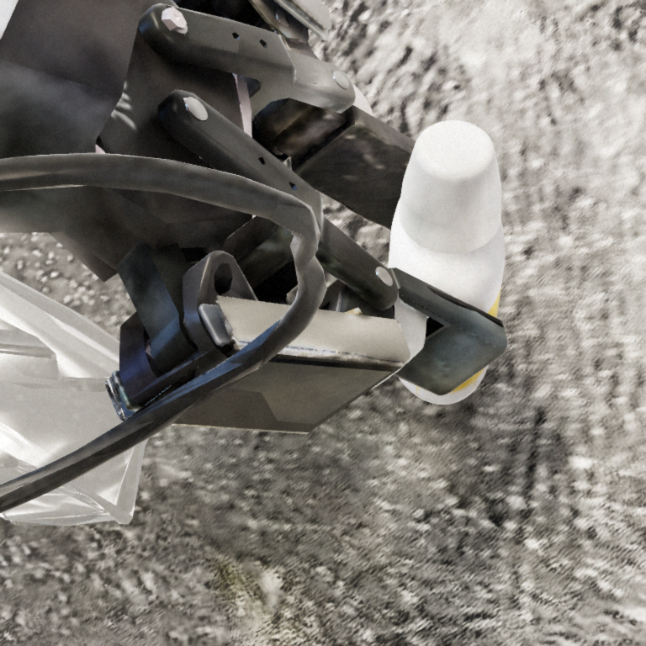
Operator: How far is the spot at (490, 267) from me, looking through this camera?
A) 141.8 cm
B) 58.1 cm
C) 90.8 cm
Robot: B
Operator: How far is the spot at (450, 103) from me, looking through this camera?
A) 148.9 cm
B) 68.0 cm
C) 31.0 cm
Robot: B
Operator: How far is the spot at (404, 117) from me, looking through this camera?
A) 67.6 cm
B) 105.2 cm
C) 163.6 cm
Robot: A
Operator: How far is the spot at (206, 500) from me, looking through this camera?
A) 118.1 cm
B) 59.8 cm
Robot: B
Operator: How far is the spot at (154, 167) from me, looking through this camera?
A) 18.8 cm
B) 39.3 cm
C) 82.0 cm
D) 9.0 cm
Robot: B
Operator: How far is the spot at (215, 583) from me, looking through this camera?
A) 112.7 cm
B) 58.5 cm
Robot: B
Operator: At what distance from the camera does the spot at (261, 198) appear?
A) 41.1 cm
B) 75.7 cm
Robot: A
